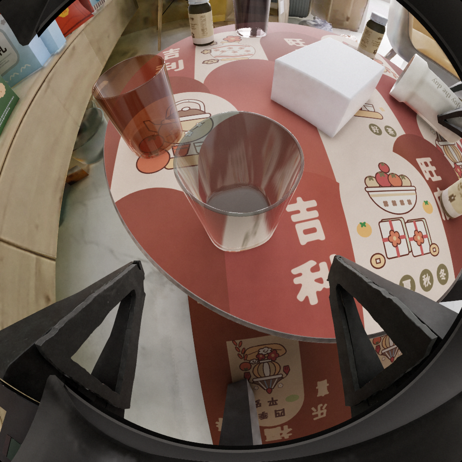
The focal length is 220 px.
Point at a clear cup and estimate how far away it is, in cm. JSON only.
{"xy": [230, 155], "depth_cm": 15.8}
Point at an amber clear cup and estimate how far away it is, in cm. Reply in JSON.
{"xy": [127, 105], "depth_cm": 14.5}
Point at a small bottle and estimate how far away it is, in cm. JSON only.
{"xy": [374, 29], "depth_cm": 22.4}
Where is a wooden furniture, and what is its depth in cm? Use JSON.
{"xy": [26, 216], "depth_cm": 34.8}
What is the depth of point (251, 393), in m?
0.465
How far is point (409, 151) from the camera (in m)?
0.218
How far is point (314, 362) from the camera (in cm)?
52.2
